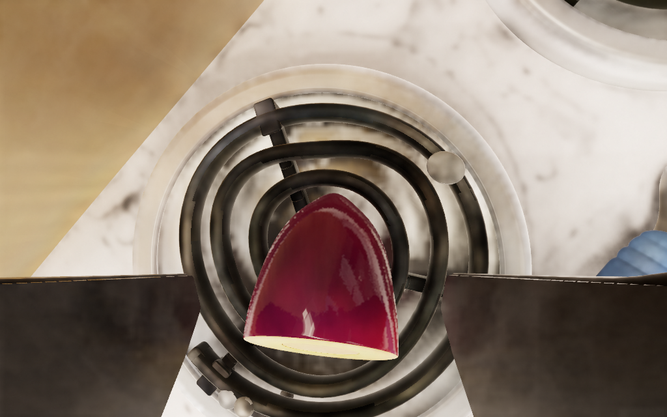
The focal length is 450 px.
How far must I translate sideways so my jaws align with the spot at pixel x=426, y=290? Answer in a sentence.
Measured left/right from the fingertips, the spot at pixel x=426, y=290 sits 31 mm right.
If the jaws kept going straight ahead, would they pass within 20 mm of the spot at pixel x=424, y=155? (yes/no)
no
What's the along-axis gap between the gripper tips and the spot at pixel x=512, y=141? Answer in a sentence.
The fingertips would draw even with the spot at pixel x=512, y=141 after a forward move of 54 mm.
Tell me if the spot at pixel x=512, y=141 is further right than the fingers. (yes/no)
yes
